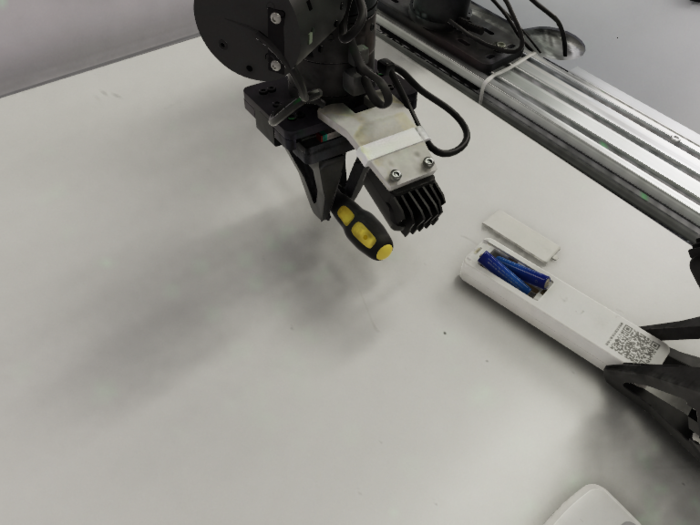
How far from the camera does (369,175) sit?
1.249 feet

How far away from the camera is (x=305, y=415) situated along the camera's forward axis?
38.8cm

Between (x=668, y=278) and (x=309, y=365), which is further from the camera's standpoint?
(x=668, y=278)

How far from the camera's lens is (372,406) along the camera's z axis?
0.394 meters

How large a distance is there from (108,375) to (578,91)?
512 millimetres

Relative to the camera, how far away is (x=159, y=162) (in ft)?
1.752

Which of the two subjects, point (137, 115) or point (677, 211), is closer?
point (677, 211)

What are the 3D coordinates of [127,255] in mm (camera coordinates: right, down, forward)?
(-163, -5, 464)

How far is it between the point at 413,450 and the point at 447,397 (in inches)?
1.74

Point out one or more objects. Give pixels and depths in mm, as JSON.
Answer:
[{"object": "white remote control", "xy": [577, 324], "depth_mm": 418}]

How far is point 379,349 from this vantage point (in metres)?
0.423

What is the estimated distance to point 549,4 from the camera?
2.468ft

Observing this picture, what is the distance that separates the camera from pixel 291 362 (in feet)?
1.353

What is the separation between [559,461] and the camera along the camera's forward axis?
0.376m

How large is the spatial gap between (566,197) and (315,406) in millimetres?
296

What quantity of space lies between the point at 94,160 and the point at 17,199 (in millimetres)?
67

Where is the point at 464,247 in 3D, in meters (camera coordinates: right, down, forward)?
(0.091, -0.012, 0.491)

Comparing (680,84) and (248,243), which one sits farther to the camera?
(680,84)
